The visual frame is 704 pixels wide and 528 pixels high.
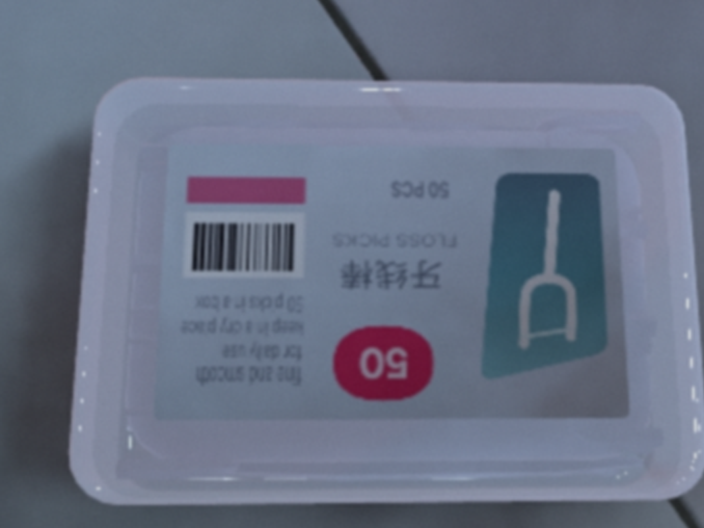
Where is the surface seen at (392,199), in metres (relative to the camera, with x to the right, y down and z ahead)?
(0.005, -0.009, 0.113)

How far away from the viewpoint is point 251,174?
0.375ft

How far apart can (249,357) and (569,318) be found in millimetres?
41

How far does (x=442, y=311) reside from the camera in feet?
0.36

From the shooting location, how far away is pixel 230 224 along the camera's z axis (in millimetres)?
113

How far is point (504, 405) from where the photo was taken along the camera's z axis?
10.8 centimetres

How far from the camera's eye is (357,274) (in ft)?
0.37

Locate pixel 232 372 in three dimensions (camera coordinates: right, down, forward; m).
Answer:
(-0.015, 0.014, 0.110)

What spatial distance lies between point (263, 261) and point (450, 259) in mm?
24

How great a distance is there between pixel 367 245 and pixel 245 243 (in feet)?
0.05

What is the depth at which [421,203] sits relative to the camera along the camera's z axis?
0.372 ft

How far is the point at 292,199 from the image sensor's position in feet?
0.37

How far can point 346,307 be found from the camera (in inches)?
4.37

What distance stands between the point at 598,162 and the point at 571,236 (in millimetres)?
11
